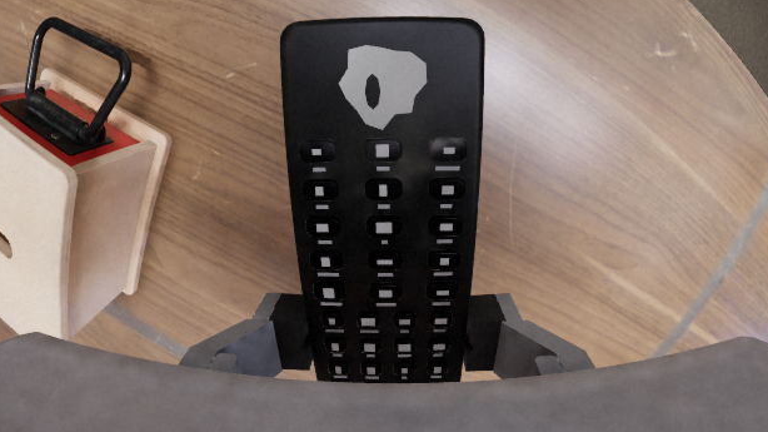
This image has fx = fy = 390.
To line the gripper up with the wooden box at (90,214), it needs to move 0.18 meters left.
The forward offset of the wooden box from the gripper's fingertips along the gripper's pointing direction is 0.07 meters.
